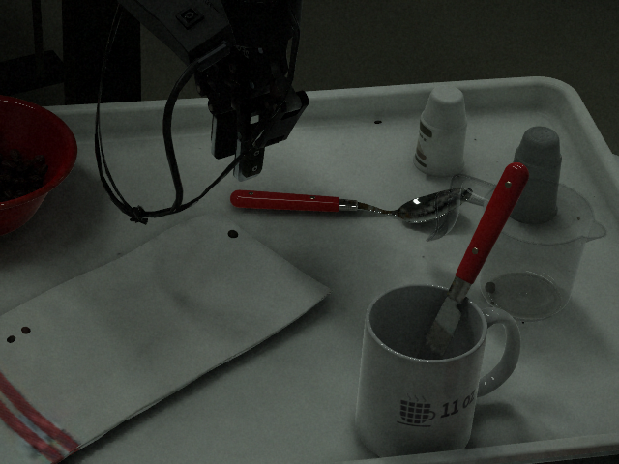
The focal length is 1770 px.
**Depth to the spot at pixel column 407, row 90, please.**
roughly 1.52 m

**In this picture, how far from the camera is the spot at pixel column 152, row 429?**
roughly 1.21 m

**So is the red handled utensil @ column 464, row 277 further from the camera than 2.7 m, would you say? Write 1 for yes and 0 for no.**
0

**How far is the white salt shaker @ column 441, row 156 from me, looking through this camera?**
roughly 1.45 m

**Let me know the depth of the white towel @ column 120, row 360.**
roughly 1.25 m

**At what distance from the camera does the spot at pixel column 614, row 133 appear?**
roughly 2.85 m

